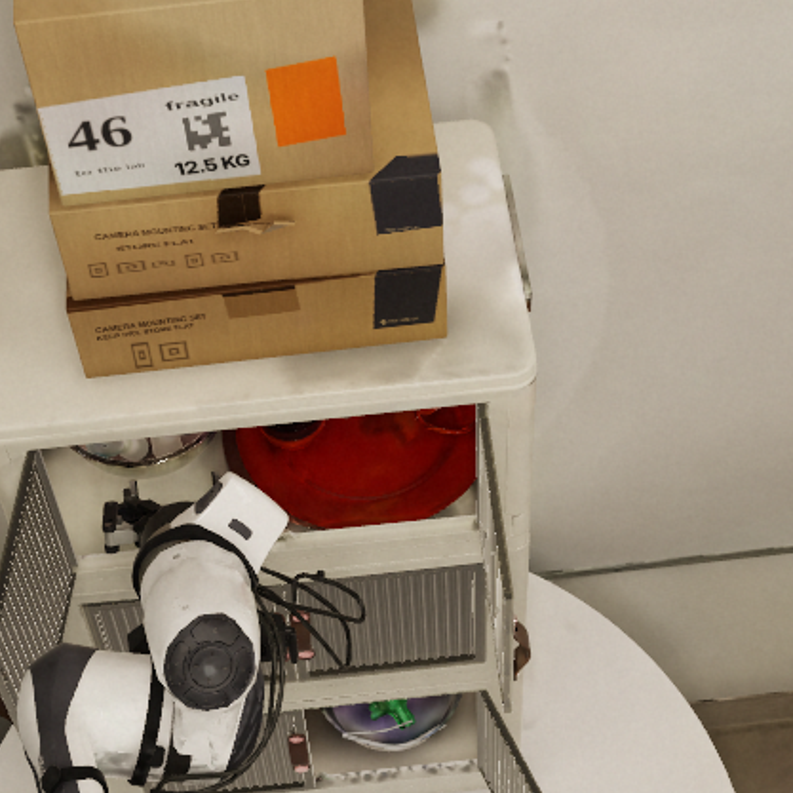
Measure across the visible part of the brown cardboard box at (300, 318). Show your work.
Actual size ≈ 30.6 cm
Opposite edges: (72, 329), (446, 312)
Size in the image = √((446 - 72)² + (329 - 312)²) = 374 px
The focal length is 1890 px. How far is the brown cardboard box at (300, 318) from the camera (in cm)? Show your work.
Depth = focal length × actual size / size in the image = 1890 × 30.6 / 374 = 154.6 cm
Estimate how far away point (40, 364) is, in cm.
159.8
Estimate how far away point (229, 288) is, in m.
1.508
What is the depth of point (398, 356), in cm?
157.4
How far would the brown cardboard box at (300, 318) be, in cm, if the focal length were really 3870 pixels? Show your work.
Depth = focal length × actual size / size in the image = 3870 × 30.6 / 374 = 316.6 cm
